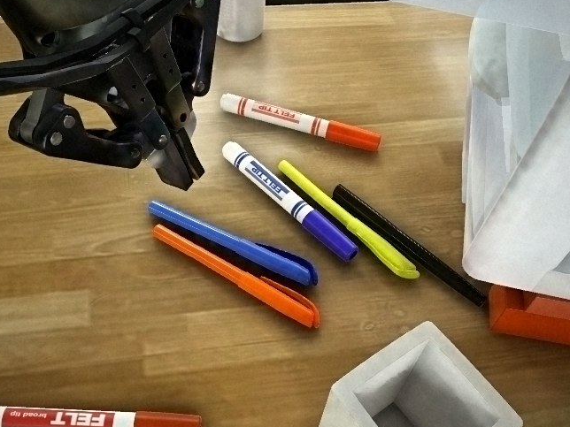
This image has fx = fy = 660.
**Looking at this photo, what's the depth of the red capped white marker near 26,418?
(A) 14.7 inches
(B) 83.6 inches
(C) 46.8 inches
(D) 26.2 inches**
A

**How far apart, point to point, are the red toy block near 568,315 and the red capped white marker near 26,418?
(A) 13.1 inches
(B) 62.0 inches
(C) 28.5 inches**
A

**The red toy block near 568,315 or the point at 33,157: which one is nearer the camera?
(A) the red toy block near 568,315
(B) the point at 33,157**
A

